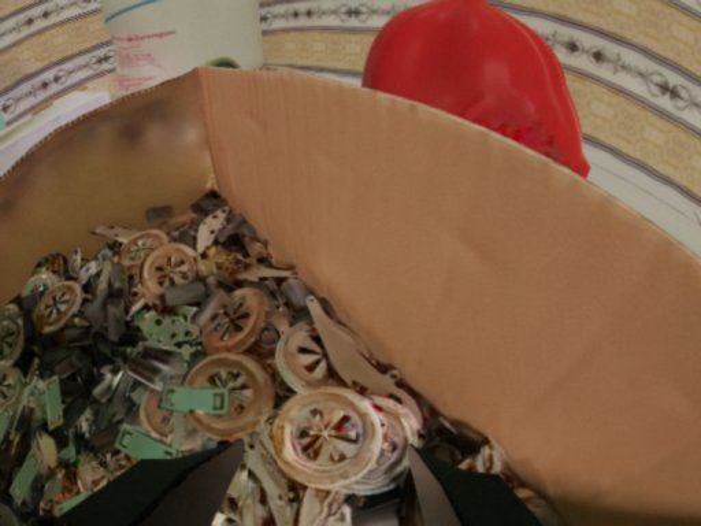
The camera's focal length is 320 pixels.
<question>hey which is further back, the slotted disc at x=370, y=426 or the spot at x=73, y=196</question>
<answer>The spot at x=73, y=196.</answer>
<question>What's the z-distance of the small green clip at x=128, y=440 from the camera? Give it in centimetres. A rough figure will do.</question>
<answer>9 centimeters.</answer>
<question>Measure the straight-line distance from the slotted disc at x=370, y=426 to the spot at x=73, y=196. Give it in centimetres. A rough figure will do.</question>
<answer>22 centimeters.</answer>
<question>how far is it the spot at x=193, y=73 to the small green clip at x=128, y=440
Give it in centimetres. A rough figure will do.</question>
<answer>20 centimeters.</answer>
<question>The spot at x=496, y=29 to the spot at x=523, y=495, how far? Give it in centimetres. A rough figure will do.</question>
<answer>33 centimeters.</answer>
